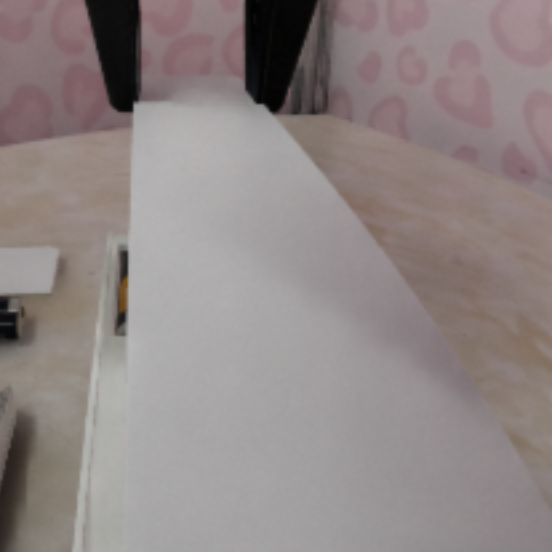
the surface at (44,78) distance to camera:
55.0 cm.
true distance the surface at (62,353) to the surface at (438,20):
50.8 cm.
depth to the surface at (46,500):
15.1 cm.
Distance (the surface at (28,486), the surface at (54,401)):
3.9 cm.
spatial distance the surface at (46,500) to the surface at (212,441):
13.4 cm.
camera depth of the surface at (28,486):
15.4 cm.
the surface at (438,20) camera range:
57.7 cm.
